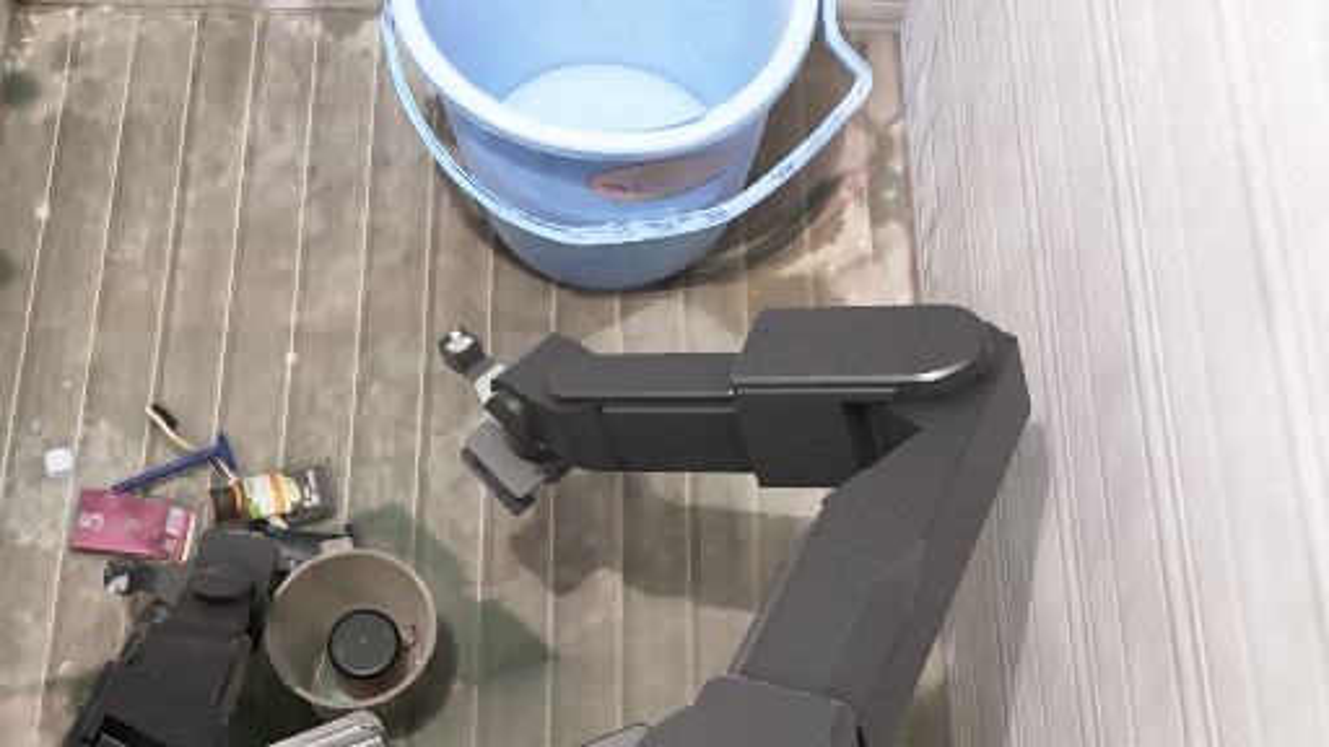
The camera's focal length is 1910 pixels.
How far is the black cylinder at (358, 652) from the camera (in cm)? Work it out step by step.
Real size: about 6.9 cm
Opposite edges: (337, 676), (391, 617)
Size in pixels = sqrt((391 - 337)^2 + (676 - 617)^2) = 80 px
Depth = focal length * real size / size in pixels = 1910 * 6.9 / 80 = 164.7 cm
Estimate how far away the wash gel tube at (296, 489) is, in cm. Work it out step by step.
Real size: about 8.8 cm
Opposite edges: (241, 500), (329, 483)
Size in pixels = sqrt((329 - 241)^2 + (500 - 483)^2) = 90 px
Depth = focal length * real size / size in pixels = 1910 * 8.8 / 90 = 186.8 cm
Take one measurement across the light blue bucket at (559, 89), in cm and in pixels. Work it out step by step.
Real size: about 36.4 cm
Opposite edges: (425, 143), (824, 143)
Size in pixels = 824 - 425 = 399 px
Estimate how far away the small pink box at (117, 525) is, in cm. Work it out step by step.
Real size: about 10.5 cm
Opposite edges: (78, 519), (191, 538)
Size in pixels = sqrt((191 - 78)^2 + (538 - 519)^2) = 115 px
Depth = focal length * real size / size in pixels = 1910 * 10.5 / 115 = 174.4 cm
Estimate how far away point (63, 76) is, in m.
2.001
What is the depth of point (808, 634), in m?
1.066
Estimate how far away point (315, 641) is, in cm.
171.4
